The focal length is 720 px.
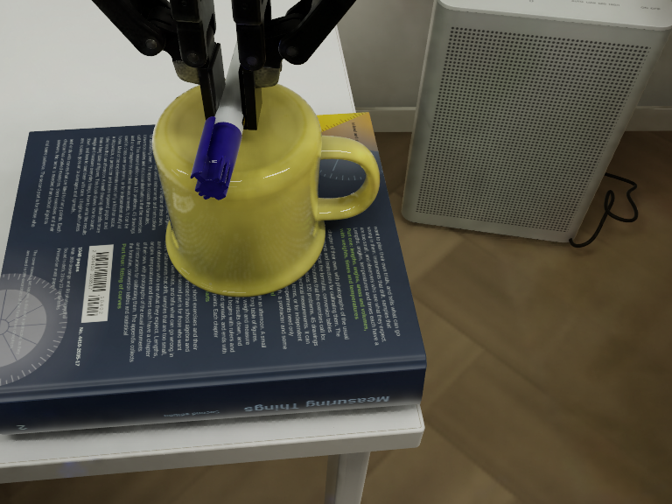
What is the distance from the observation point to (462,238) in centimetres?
145.2

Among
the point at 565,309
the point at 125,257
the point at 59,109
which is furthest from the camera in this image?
the point at 565,309

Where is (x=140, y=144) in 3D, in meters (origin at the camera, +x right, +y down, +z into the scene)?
(-0.132, -0.072, 0.479)

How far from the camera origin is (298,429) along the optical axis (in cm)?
40.6

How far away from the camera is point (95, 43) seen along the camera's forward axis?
62.3 centimetres

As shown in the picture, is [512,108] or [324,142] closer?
[324,142]

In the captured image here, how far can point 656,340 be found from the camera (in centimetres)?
131.9

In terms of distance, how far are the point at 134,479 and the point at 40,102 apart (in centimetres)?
72.4

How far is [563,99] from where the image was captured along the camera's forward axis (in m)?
1.179

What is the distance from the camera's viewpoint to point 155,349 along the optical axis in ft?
1.257

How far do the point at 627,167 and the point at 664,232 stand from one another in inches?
7.31

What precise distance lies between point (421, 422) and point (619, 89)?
0.907 meters

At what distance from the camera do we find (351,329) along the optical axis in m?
0.397

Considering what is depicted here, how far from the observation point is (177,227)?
1.278ft

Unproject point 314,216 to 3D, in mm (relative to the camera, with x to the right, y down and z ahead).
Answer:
(-12, -20, 407)

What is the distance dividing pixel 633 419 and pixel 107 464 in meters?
1.040

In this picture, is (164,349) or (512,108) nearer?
(164,349)

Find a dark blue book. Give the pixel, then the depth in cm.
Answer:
(59,293), 40.2 cm
